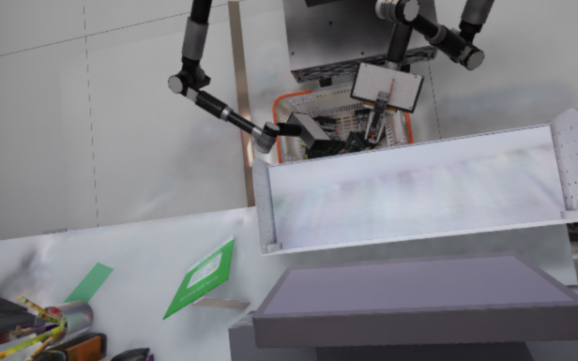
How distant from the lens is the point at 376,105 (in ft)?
3.04

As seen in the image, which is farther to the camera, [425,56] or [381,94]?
[425,56]

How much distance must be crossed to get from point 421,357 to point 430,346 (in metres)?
0.02

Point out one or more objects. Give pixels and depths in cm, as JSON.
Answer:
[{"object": "green sign", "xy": [205, 275], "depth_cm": 86.2}, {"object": "white basket", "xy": [281, 101], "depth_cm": 159.5}, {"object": "silver pen cup", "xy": [75, 318], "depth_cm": 94.3}]

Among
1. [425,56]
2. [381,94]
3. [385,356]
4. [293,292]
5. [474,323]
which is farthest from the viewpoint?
[425,56]

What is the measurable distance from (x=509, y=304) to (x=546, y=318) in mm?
37

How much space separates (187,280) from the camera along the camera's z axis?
2.954 feet

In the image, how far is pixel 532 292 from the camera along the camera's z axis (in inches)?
18.65

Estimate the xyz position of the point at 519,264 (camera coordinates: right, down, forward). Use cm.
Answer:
(32.8, 12.0, 57.8)

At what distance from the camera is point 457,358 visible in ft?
1.97

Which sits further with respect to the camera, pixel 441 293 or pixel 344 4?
pixel 344 4

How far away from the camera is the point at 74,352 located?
884 mm

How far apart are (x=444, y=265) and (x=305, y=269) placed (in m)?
0.22

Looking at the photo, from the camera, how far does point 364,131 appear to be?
1.71m

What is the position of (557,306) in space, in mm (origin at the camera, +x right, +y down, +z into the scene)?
(285, 133, 429)

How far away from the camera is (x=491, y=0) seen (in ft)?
3.45

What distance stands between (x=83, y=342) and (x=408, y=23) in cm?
102.4

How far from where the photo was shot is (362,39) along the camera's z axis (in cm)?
137.7
